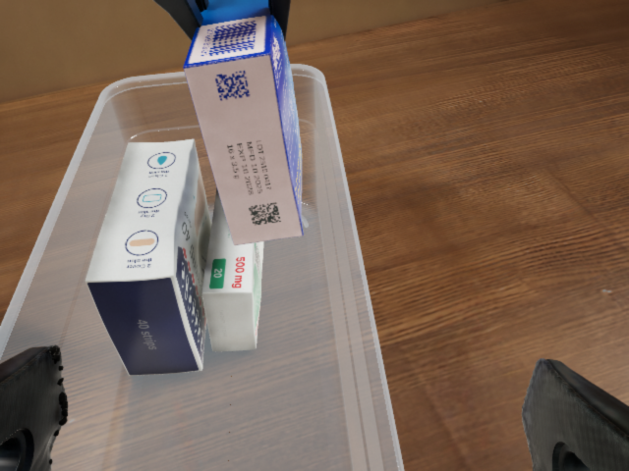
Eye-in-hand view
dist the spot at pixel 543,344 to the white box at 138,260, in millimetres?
215
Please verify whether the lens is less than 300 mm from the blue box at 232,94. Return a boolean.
true
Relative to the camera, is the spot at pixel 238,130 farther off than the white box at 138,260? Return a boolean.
false
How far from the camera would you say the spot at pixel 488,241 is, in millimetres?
352
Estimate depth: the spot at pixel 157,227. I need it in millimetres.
256
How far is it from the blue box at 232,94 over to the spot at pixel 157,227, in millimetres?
96
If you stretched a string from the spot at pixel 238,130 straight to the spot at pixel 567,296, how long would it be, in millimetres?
227
